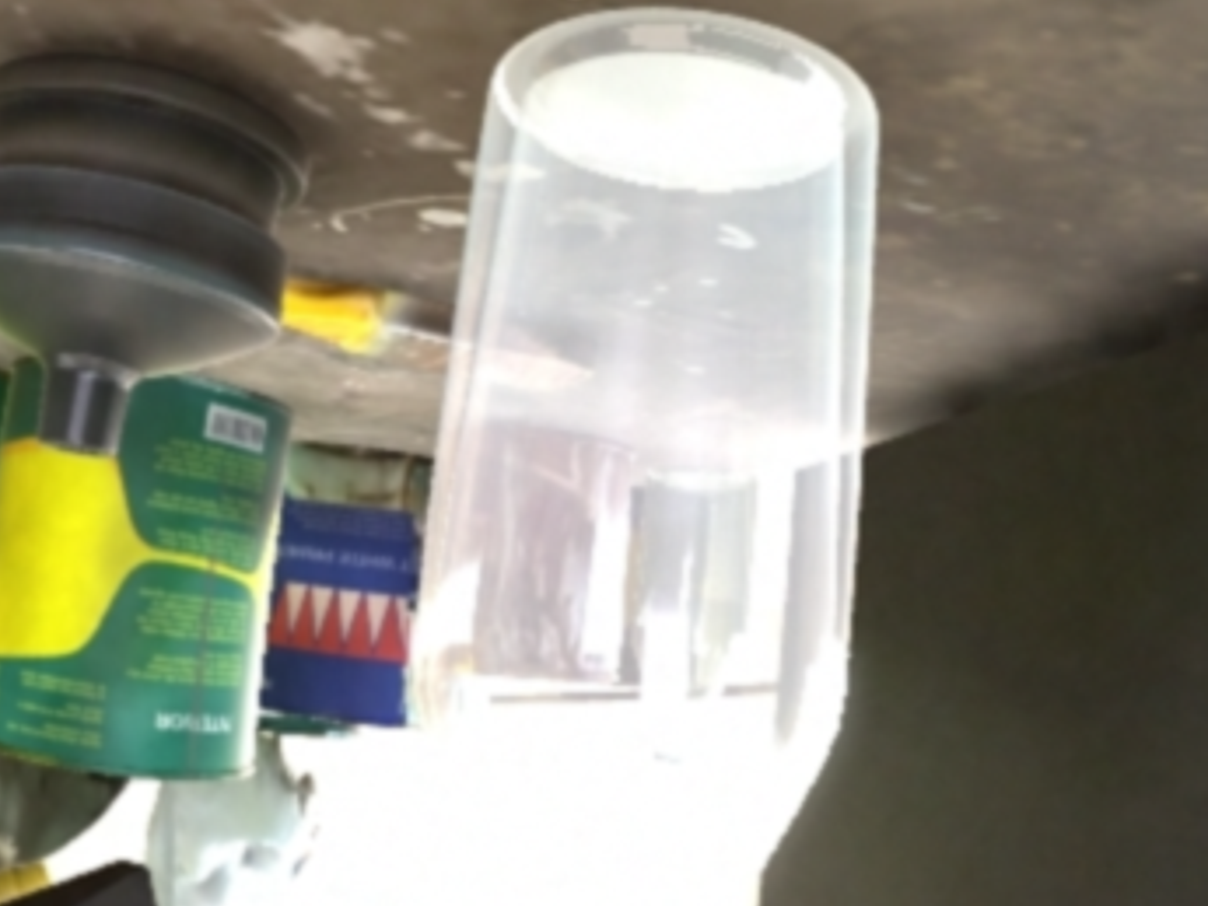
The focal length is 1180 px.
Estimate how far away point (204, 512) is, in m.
0.555
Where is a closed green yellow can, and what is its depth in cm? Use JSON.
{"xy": [96, 564], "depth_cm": 51.9}
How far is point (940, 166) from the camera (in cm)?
25.1
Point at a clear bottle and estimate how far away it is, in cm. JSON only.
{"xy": [632, 494], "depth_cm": 15.7}
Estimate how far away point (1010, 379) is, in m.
0.429
